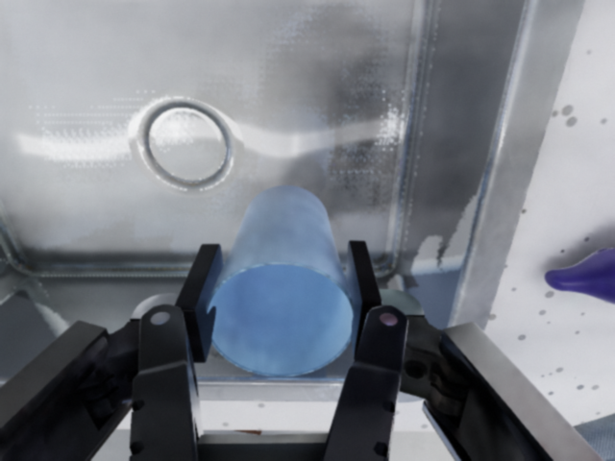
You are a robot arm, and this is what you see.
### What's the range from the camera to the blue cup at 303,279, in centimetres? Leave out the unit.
18.1

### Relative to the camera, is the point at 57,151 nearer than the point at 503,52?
No

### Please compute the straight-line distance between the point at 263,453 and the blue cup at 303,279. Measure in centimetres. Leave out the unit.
10.1

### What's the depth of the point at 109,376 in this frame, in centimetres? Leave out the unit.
10.6

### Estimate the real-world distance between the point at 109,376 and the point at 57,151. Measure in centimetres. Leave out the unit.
13.6

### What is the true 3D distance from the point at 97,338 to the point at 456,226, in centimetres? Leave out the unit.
11.8

